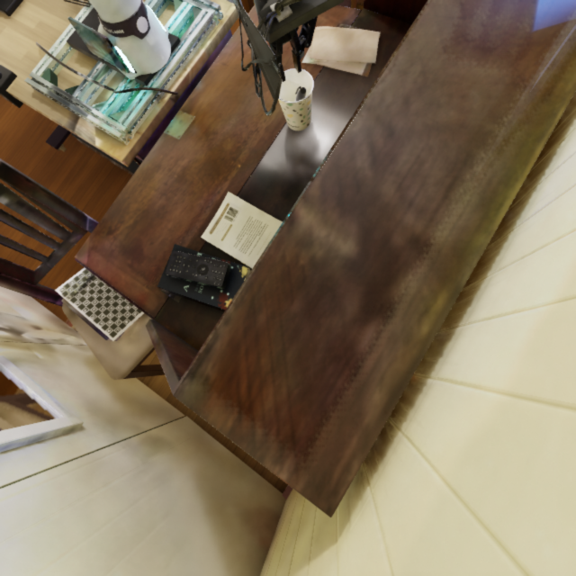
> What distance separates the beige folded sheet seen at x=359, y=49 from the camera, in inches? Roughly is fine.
Looks like 33 inches.
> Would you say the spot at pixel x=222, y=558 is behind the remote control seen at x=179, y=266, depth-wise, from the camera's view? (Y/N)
Y
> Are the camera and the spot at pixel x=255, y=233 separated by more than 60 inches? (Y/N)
N
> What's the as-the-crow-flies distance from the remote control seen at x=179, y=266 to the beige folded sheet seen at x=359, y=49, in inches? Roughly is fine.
It's about 28 inches.
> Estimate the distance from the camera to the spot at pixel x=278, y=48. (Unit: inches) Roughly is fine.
The spot at pixel x=278, y=48 sits about 24 inches away.
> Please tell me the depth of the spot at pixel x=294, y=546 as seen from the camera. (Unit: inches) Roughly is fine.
Its depth is about 27 inches.
